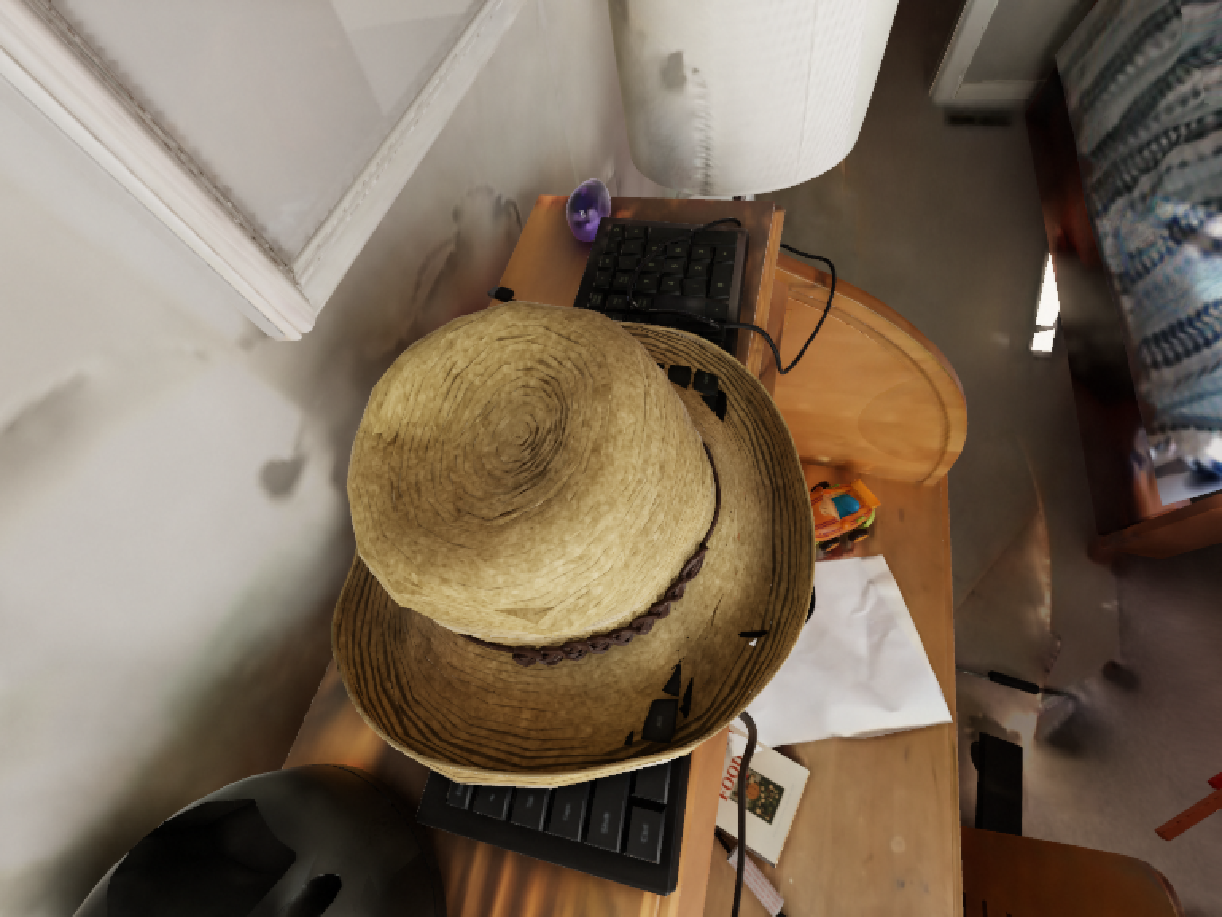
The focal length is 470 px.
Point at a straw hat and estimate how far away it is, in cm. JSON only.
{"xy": [486, 505], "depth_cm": 19.3}
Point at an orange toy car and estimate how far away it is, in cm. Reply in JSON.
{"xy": [844, 516], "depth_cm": 67.3}
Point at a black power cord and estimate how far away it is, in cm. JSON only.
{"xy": [754, 881], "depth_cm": 52.6}
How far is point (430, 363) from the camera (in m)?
0.228
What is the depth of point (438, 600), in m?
0.187
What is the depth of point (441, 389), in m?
0.229
